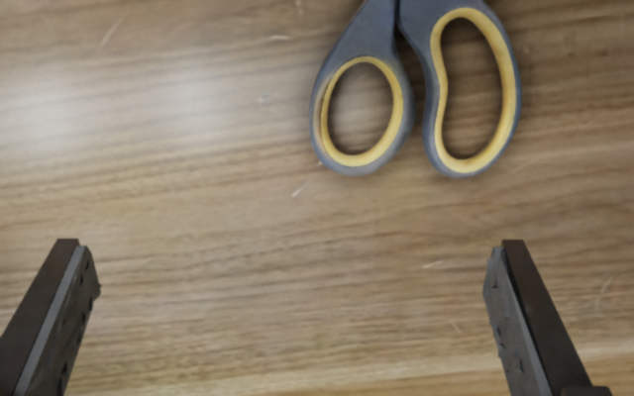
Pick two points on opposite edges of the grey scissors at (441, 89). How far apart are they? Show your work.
True size ≈ 8.3 cm
Edges: (312, 89), (522, 89)
Apparent size = 522 - 312 = 210 px
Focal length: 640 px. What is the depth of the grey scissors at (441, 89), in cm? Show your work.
Depth = focal length × true size / apparent size = 640 × 8.3 / 210 = 25.3 cm
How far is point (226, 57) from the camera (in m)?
0.252
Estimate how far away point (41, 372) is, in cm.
11.3
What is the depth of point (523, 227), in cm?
28.7
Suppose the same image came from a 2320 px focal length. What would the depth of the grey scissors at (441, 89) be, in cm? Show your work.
Depth = focal length × true size / apparent size = 2320 × 8.3 / 210 = 91.7 cm
